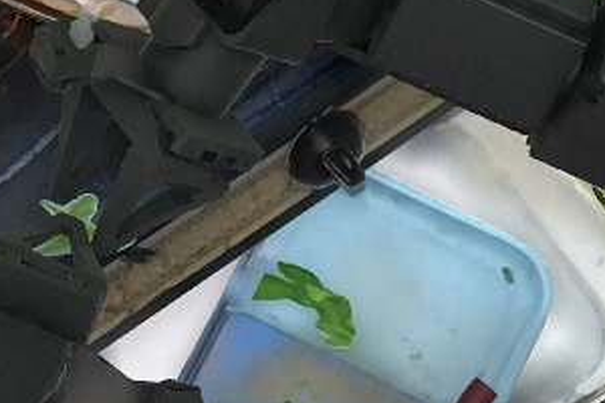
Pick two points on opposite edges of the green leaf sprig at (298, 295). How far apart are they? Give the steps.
True size ≈ 7.0 cm
Opposite edges: (264, 274), (356, 332)
Apparent size = sqrt((356 - 264)^2 + (332 - 274)^2) = 109 px
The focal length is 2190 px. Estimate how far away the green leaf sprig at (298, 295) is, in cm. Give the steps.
Distance from the camera = focal length * true size / apparent size = 2190 * 7.0 / 109 = 140.6 cm
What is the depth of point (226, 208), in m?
1.362
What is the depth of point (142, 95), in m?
1.152
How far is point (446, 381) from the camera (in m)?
1.403
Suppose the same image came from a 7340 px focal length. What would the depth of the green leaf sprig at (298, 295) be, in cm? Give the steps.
Distance from the camera = focal length * true size / apparent size = 7340 * 7.0 / 109 = 471.4 cm
